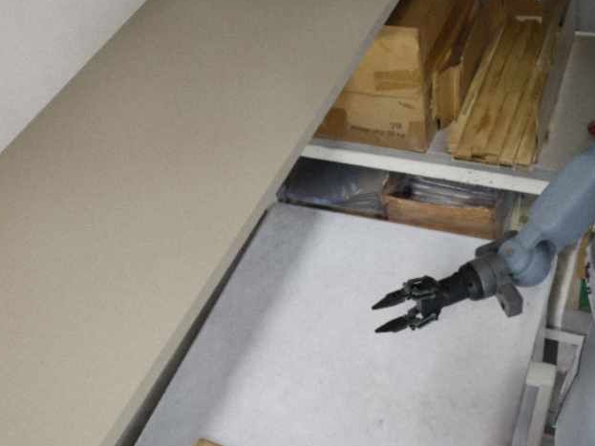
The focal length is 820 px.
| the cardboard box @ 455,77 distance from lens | 5.6 feet |
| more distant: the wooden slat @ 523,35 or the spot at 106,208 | the wooden slat @ 523,35 |
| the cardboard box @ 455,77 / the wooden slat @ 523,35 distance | 1.3 feet |
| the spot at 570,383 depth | 3.7 feet |
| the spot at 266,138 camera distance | 3.9 feet |
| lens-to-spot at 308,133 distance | 3.9 feet |
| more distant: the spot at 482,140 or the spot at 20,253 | the spot at 482,140 |
